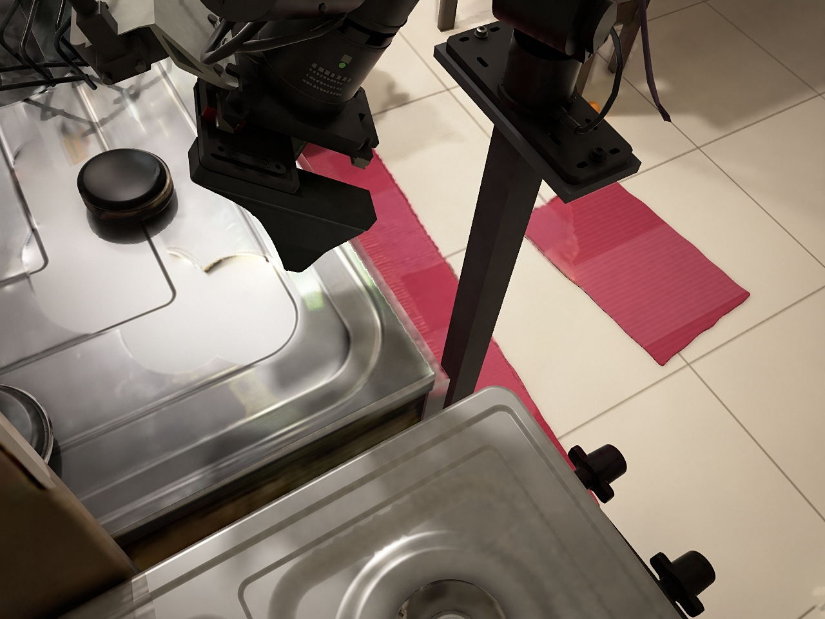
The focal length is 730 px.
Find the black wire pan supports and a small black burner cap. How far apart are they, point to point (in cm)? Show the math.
Black wire pan supports: pixel (33, 66), depth ≈ 60.0 cm
Small black burner cap: pixel (127, 175), depth ≈ 55.7 cm
Offset in the image plane ≈ 13.5 cm
Depth offset = 60.0 − 55.7 = 4.3 cm
Straight-line distance = √(offset in the image plane² + depth offset²) = √(13.5² + 4.3²) = 14.2 cm
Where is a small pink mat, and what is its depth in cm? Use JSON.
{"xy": [601, 233], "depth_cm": 168.8}
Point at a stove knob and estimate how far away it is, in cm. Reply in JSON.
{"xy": [594, 472], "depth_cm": 50.2}
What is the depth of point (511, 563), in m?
0.44
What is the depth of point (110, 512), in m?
0.44
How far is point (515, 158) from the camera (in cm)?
68.2
